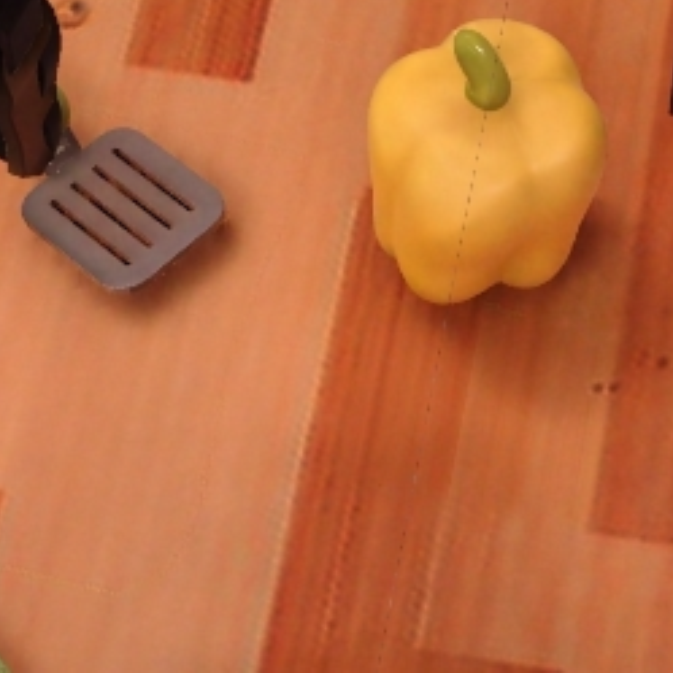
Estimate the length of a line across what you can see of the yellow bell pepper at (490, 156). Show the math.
True size ~ 5.0 cm
Edge pixels: (370, 180), (608, 133)
Size in the image = sqrt((608 - 370)**2 + (180 - 133)**2) = 243 px
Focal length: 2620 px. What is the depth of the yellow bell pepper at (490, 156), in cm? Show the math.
Depth = focal length * true size / size in the image = 2620 * 5.0 / 243 = 53.9 cm
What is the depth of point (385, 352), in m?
0.553
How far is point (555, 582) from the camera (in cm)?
52.5
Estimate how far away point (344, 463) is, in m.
0.539
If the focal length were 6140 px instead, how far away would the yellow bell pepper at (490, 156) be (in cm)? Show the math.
Depth = focal length * true size / size in the image = 6140 * 5.0 / 243 = 126.3 cm
